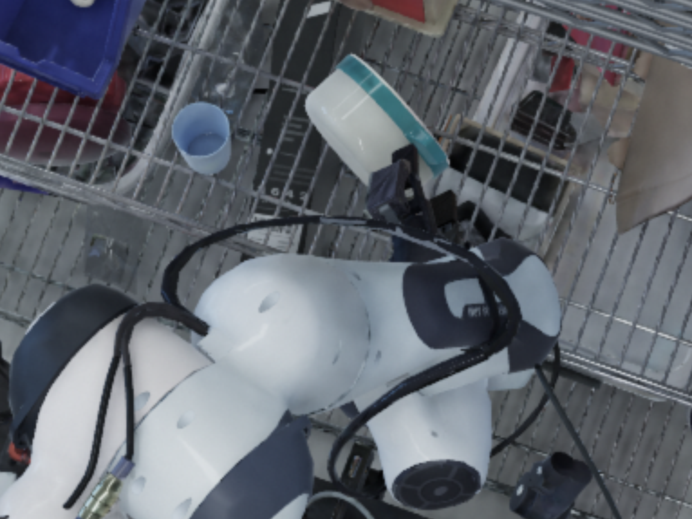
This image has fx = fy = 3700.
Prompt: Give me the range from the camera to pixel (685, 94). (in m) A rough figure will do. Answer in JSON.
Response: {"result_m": 3.1}

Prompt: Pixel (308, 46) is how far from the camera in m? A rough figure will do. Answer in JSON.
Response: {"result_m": 3.7}

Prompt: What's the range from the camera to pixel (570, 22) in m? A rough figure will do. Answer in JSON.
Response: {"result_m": 2.4}

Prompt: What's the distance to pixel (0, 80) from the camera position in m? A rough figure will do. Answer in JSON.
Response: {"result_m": 3.6}

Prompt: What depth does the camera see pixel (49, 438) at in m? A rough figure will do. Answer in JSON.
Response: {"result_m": 2.4}

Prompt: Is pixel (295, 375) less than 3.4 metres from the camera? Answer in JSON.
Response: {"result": true}

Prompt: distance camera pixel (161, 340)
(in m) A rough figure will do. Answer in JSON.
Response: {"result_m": 2.4}

